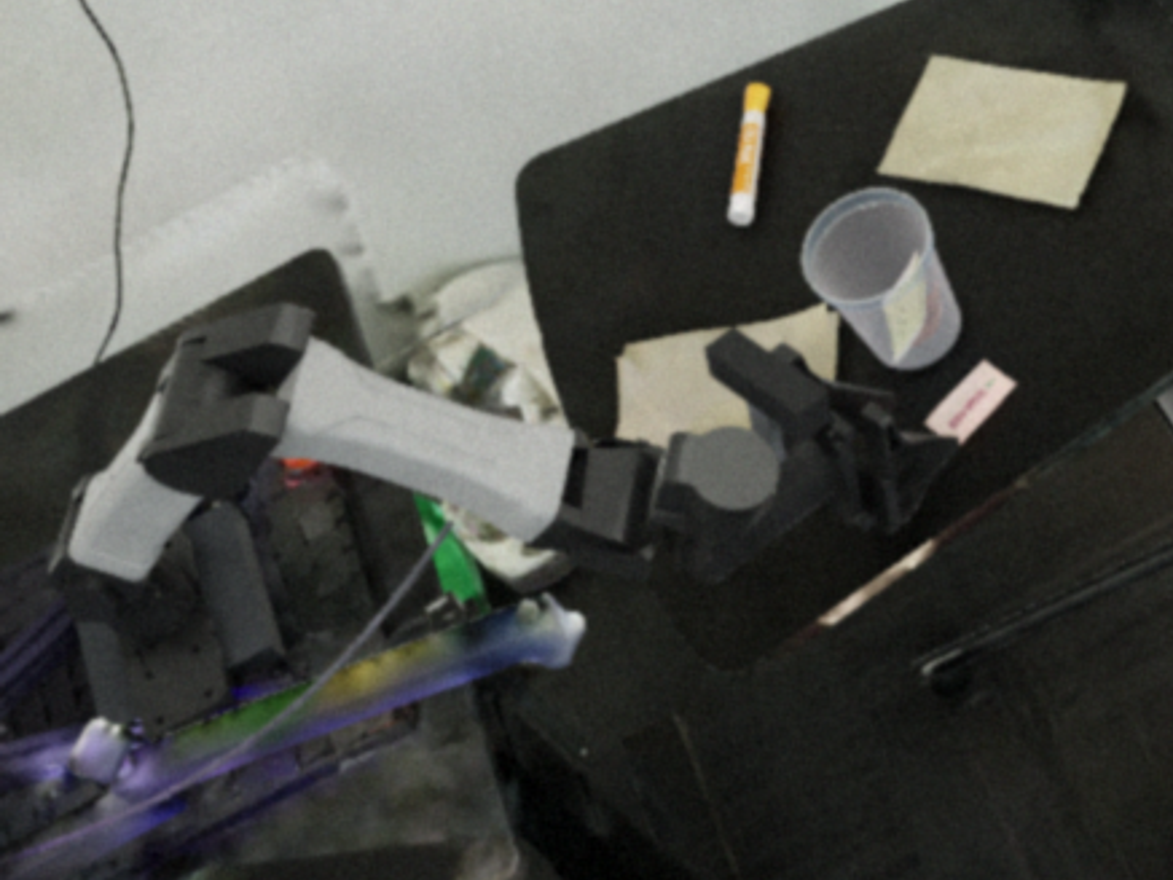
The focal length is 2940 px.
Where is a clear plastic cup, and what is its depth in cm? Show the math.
Location: (889, 317)
Endpoints: (829, 206), (955, 341)
Apparent size = sqrt((955 - 829)^2 + (341 - 206)^2) = 185 px
True size: about 13.2 cm
Depth = focal length * true size / apparent size = 2940 * 13.2 / 185 = 209.8 cm
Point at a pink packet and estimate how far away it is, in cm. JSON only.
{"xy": [964, 398], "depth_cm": 202.9}
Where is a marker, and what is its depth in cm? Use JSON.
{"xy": [752, 138], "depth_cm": 219.9}
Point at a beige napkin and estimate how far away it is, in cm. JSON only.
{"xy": [1005, 124], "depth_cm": 214.3}
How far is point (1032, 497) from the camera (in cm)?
314.1
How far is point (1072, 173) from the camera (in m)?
2.098
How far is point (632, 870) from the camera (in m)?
2.600
